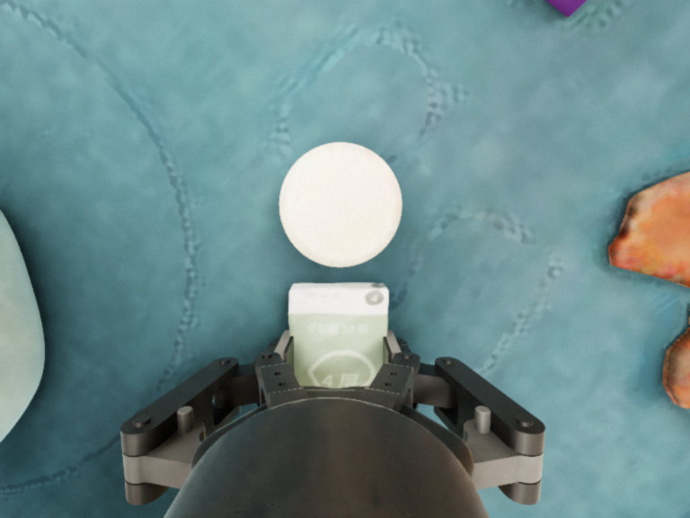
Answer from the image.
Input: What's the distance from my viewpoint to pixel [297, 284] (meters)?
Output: 0.204 m
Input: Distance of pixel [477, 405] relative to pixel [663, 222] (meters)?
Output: 0.157 m
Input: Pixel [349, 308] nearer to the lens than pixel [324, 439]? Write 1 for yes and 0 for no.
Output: 0
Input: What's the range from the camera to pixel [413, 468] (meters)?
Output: 0.062 m
